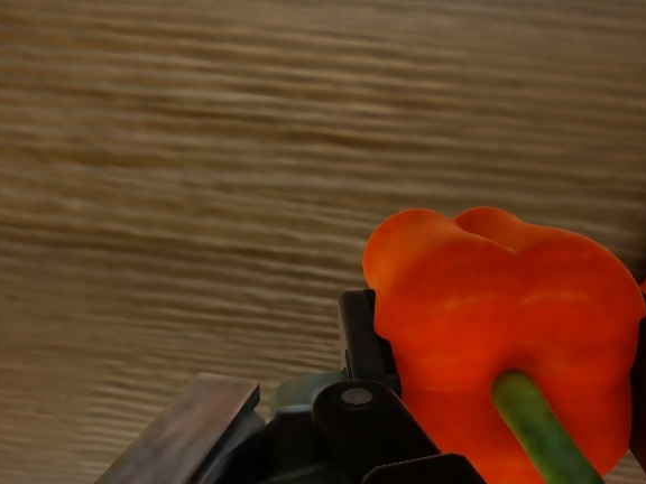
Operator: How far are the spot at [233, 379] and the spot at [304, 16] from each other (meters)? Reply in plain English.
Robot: Measured in 3D, the distance from the spot at [233, 379] to the spot at [304, 16] is 0.148 m.
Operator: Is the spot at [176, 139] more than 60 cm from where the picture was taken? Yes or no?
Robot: no
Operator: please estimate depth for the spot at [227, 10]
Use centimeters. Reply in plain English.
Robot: The camera is separated from the spot at [227, 10] by 24.3 cm.
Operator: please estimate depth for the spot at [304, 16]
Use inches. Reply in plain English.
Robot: The camera is separated from the spot at [304, 16] by 9.6 in.
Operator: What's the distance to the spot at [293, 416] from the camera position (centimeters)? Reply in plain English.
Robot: The camera sees the spot at [293, 416] at a depth of 12.8 cm.
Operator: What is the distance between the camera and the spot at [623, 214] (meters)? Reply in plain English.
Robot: The distance between the lens and the spot at [623, 214] is 0.270 m.
